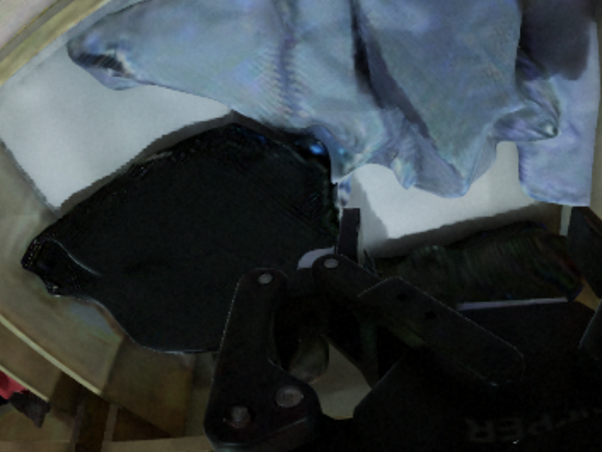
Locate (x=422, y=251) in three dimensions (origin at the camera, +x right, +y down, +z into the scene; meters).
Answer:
(0.129, 0.027, 0.424)

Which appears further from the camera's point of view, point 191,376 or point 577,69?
point 191,376

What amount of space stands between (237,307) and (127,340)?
47.3 centimetres

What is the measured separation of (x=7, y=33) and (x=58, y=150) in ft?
0.929

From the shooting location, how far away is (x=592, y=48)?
238mm

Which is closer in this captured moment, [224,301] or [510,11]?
[510,11]

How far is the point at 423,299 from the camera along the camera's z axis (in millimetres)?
87

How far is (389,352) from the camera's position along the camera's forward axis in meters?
0.099

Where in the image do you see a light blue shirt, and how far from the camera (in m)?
(452, 26), 0.228 m

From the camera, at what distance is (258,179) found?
32.0 cm

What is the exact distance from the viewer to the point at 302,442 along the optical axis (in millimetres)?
72

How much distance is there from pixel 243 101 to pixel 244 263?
154 millimetres

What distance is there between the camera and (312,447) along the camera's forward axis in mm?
73

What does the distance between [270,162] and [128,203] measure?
14.3cm

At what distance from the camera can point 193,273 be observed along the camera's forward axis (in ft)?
1.253

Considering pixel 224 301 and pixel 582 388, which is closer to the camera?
pixel 582 388

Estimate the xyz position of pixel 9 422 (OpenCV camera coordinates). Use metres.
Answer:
(-0.664, 0.386, 0.679)

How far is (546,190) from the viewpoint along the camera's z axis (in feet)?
1.159
